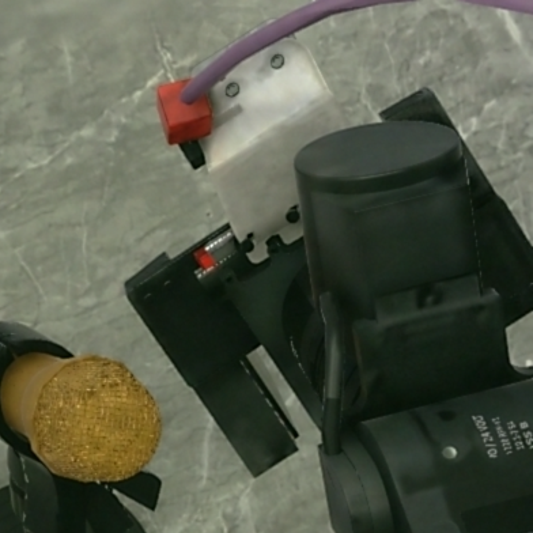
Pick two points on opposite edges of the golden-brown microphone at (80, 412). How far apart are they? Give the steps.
Real size ≈ 4.9 cm
Edge pixels: (79, 481), (82, 355)
Size in the image = √((82 - 79)² + (481 - 355)²) = 126 px
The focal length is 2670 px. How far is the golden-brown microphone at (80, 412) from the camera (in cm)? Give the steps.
Distance from the camera = focal length · real size / size in the image = 2670 · 4.9 / 126 = 103.8 cm
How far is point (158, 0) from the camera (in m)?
1.46
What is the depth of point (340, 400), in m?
0.88
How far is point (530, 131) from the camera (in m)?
1.41
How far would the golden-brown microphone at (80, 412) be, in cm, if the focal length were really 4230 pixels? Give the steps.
Distance from the camera = focal length · real size / size in the image = 4230 · 4.9 / 126 = 164.5 cm
